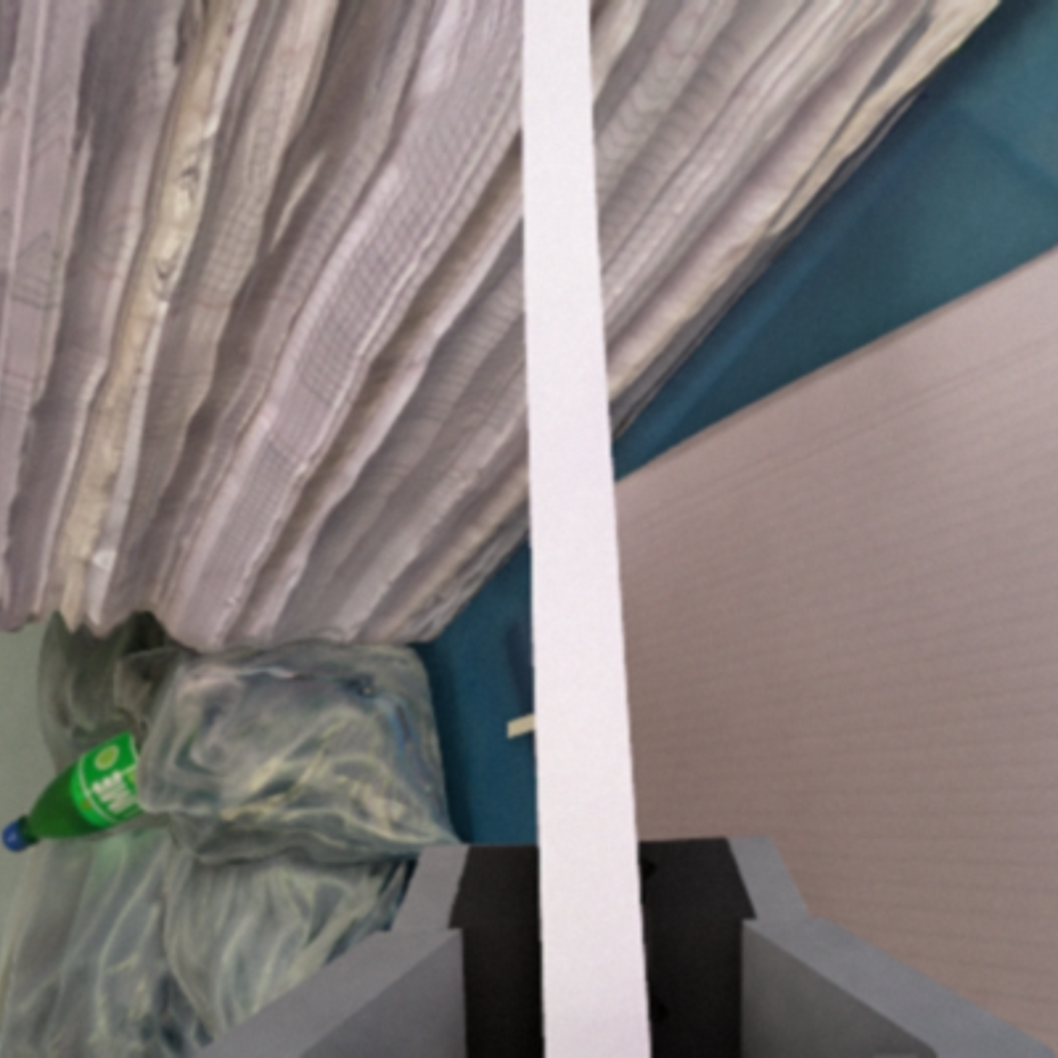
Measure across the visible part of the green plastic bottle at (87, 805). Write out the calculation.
Real size ≈ 6.9 cm
Opposite edges: (66, 767), (100, 829)
Size in pixels = √((100 − 66)² + (829 − 767)²) = 71 px
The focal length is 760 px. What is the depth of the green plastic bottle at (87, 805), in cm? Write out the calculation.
Distance = focal length × real size / size in pixels = 760 × 6.9 / 71 = 73.9 cm
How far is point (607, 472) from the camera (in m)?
0.076
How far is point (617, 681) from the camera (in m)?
0.069
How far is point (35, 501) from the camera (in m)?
0.444
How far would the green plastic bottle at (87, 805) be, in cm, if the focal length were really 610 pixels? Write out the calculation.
Distance = focal length × real size / size in pixels = 610 × 6.9 / 71 = 59.3 cm
